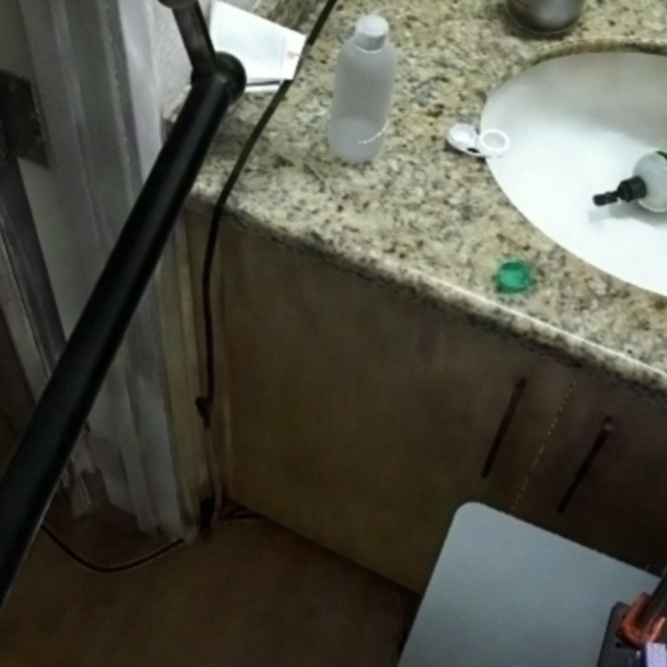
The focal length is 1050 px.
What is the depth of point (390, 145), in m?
1.080
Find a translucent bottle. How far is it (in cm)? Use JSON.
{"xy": [354, 117], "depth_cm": 101.1}
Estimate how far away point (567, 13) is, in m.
1.147
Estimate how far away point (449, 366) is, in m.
1.115
